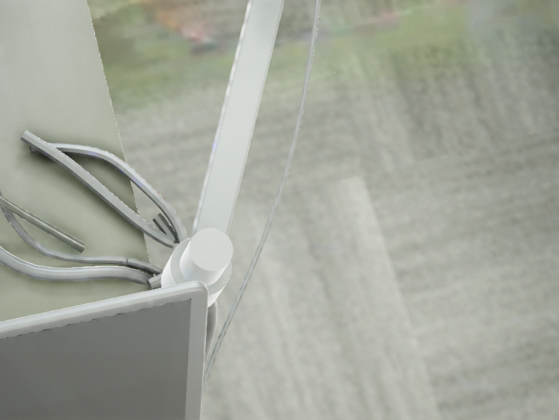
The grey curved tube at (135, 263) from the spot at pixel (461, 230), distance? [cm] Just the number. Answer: 94
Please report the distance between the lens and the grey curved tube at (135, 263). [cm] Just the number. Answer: 157
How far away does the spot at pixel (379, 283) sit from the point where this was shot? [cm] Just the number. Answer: 242
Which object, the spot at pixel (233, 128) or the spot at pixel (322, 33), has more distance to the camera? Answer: spot at pixel (322, 33)
